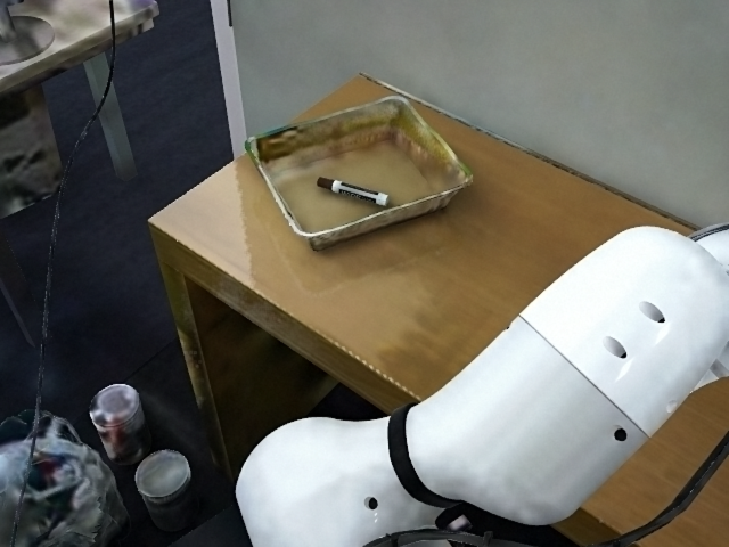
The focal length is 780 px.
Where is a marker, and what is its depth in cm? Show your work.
Pixel: (351, 188)
Endpoints: (332, 185), (388, 201)
Size in the image = √((388 − 332)² + (201 − 185)²) = 58 px
Physical size ≈ 9.3 cm
Distance from the camera = focal length × physical size / size in the image = 780 × 9.3 / 58 = 125.1 cm
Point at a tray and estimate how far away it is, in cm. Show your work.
Pixel: (394, 139)
Endpoints: (274, 198), (443, 140)
Size in the image = √((443 − 274)² + (198 − 140)²) = 179 px
Physical size ≈ 29.1 cm
Distance from the camera = focal length × physical size / size in the image = 780 × 29.1 / 179 = 126.8 cm
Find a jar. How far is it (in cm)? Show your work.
Pixel: (132, 434)
Endpoints: (98, 432), (144, 417)
Size in the image = √((144 − 98)² + (432 − 417)²) = 48 px
Physical size ≈ 10.4 cm
Distance from the camera = focal length × physical size / size in the image = 780 × 10.4 / 48 = 169.0 cm
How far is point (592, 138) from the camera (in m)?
1.25
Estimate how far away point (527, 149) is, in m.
1.34
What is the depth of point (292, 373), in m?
1.74
